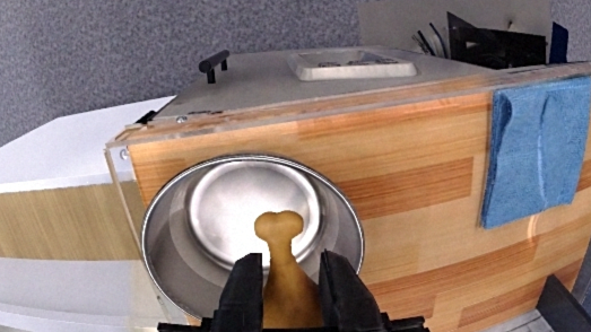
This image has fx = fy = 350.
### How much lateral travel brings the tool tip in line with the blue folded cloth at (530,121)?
right: 0.166 metres

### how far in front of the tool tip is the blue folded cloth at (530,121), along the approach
~0.058 metres

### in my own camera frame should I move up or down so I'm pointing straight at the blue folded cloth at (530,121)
up

